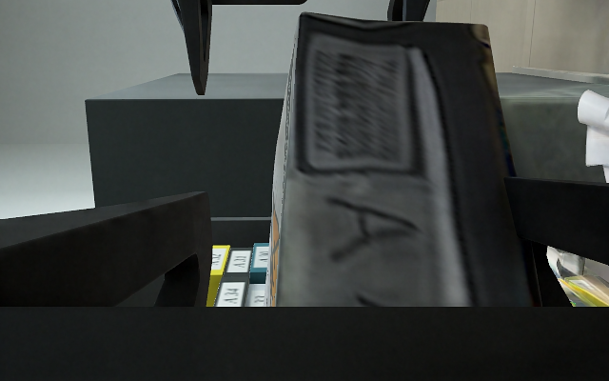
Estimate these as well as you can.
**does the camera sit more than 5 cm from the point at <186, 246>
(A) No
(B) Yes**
(B)

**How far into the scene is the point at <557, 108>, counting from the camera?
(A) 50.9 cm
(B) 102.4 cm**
(B)

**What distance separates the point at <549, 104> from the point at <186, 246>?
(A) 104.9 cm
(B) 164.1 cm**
(A)

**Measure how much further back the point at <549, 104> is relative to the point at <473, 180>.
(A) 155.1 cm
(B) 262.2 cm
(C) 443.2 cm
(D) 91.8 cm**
(D)

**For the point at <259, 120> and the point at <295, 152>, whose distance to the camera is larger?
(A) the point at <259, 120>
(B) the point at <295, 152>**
(A)

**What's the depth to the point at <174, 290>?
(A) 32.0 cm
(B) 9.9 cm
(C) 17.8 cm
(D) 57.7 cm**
(B)

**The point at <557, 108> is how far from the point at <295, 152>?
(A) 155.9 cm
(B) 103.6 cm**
(B)

